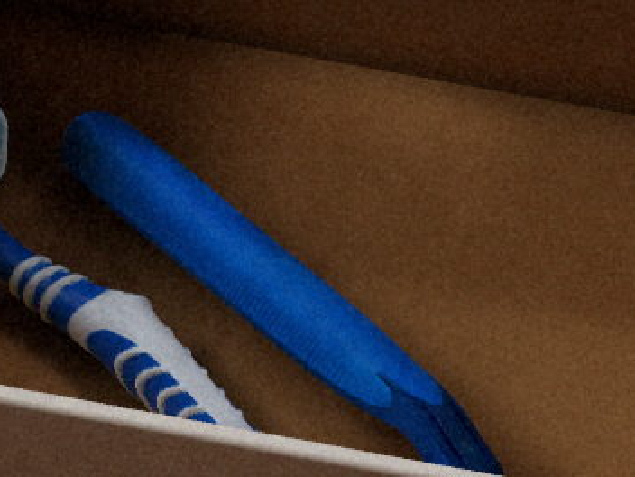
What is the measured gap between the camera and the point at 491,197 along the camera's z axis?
693 mm

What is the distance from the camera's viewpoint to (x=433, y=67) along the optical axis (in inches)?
27.98

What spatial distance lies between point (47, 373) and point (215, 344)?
27 mm

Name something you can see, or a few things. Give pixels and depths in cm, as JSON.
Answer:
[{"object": "blue razor", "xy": [123, 149], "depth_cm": 67.4}]

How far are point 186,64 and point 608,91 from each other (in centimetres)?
6.9

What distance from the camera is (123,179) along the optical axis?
2.205 ft

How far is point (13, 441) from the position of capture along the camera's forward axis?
0.521 meters

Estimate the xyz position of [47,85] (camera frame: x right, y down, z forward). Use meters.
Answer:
(-0.044, -0.025, 0.705)

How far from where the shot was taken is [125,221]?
0.683 meters

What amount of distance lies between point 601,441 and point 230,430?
15.1 cm

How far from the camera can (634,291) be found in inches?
26.77

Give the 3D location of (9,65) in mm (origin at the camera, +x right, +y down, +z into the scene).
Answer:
(-50, -28, 708)

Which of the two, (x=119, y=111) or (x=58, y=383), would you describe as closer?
(x=58, y=383)

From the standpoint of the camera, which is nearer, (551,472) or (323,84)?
(551,472)

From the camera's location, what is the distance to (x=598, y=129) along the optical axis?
2.318 ft

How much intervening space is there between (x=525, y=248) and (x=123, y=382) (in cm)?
7.4

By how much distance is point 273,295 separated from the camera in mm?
647

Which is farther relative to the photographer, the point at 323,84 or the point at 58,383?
the point at 323,84
